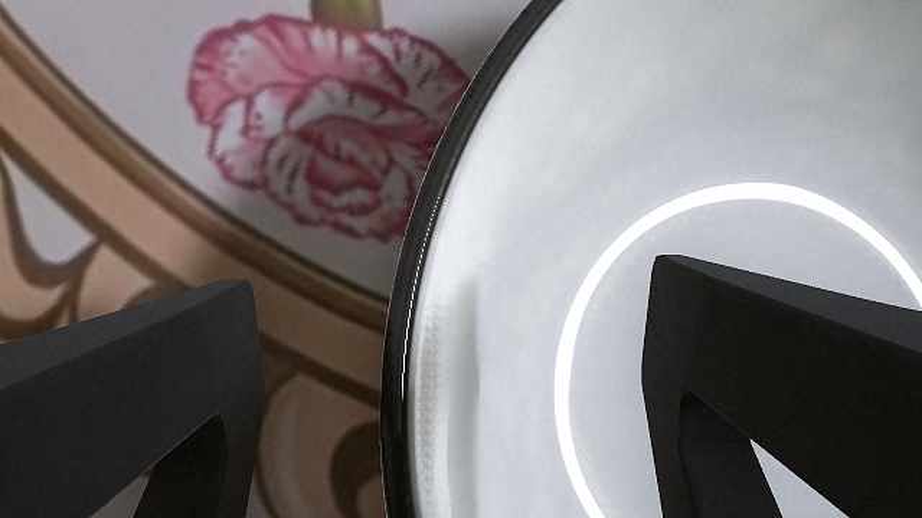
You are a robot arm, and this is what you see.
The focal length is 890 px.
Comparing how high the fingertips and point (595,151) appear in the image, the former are lower.
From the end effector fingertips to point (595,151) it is 47 mm.
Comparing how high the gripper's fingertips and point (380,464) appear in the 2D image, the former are higher.
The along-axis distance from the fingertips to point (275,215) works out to 49 mm.
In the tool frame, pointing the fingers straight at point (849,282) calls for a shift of 60 mm right and 19 mm down.
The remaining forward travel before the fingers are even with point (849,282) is 44 mm.
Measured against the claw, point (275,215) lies left.
